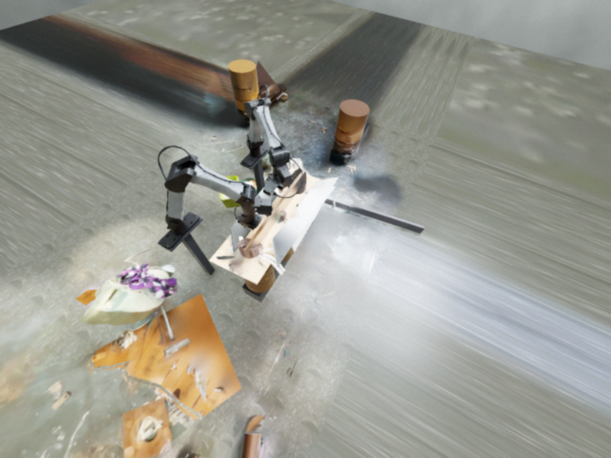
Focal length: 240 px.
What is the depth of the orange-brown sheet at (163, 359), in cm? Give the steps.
True size ≈ 51.0 cm
Edges: (144, 324), (188, 407)
Size in the image = √((188 - 144)² + (407 - 324)²) = 94 px
Distance from the camera = focal length × true size / size in the image = 240 × 51.0 / 94 = 130.2 cm
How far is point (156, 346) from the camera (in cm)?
132.4
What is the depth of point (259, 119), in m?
1.034
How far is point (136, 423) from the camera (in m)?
1.150
